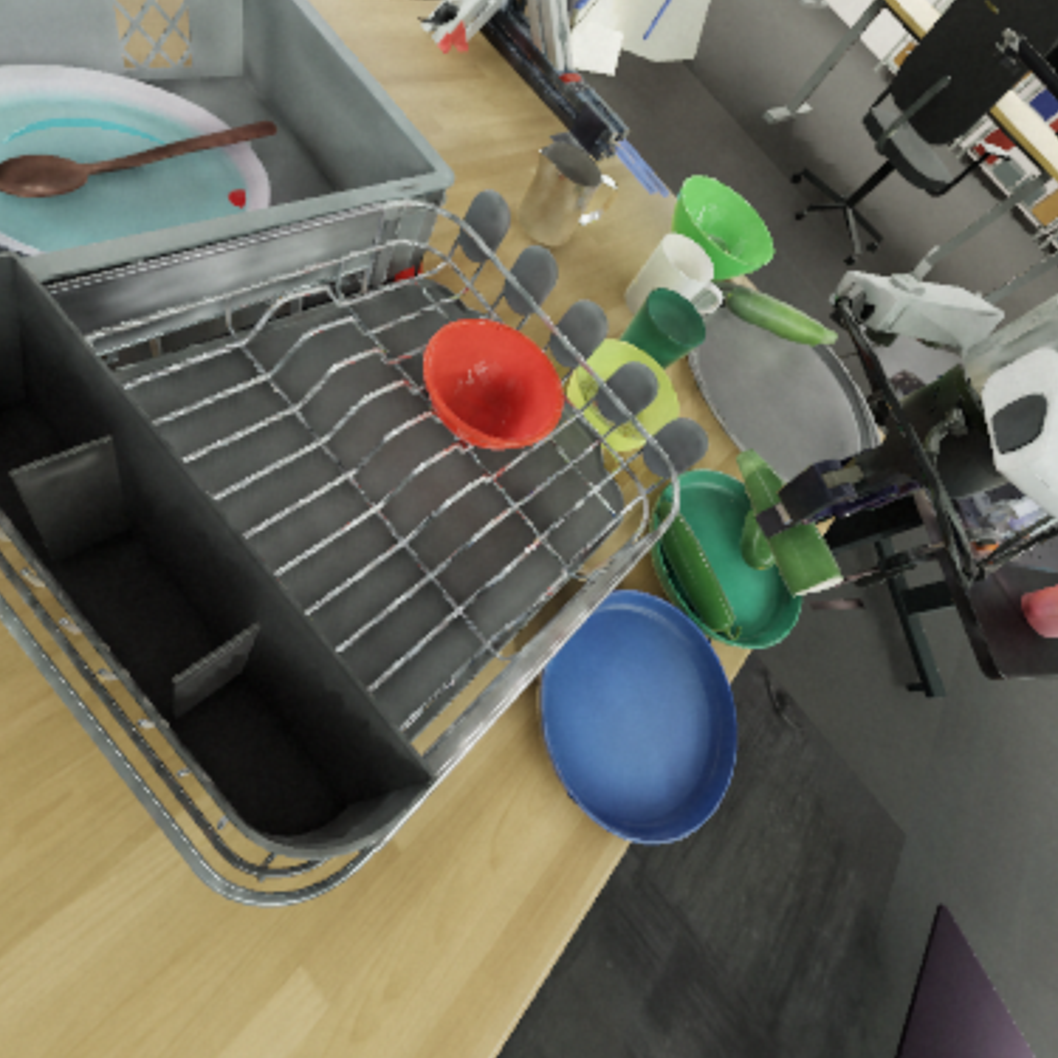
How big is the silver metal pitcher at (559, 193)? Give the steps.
True span ≈ 10.8 cm
Opposite edges: (524, 229), (593, 160)
Span in the image = √((593 - 524)² + (229 - 160)²) = 98 px
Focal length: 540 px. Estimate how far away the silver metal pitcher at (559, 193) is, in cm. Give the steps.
Distance from the camera = focal length × true span / span in the image = 540 × 10.8 / 98 = 59.5 cm
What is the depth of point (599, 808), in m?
0.399
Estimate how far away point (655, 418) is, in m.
0.575
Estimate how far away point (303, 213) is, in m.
0.365
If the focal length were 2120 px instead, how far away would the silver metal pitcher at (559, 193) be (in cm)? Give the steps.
Distance from the camera = focal length × true span / span in the image = 2120 × 10.8 / 98 = 233.6 cm
